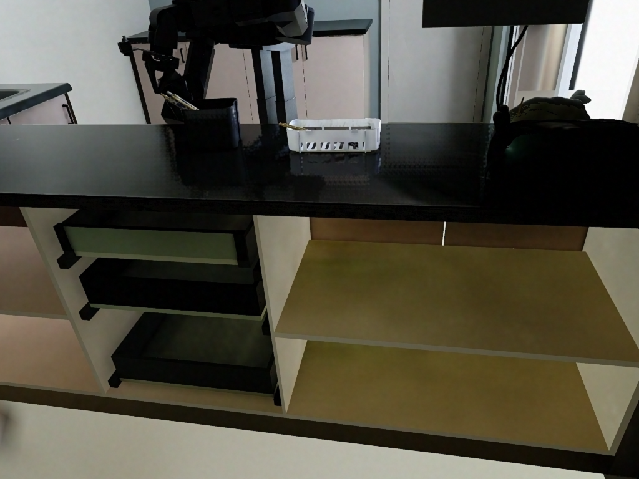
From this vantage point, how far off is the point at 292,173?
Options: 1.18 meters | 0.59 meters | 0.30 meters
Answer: 1.18 meters
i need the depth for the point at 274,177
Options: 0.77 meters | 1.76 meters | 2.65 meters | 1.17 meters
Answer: 1.17 meters
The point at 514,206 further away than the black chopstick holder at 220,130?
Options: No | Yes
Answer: No
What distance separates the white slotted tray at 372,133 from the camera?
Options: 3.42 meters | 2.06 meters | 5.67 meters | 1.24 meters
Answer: 1.24 meters
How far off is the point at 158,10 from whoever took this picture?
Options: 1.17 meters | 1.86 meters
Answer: 1.17 meters
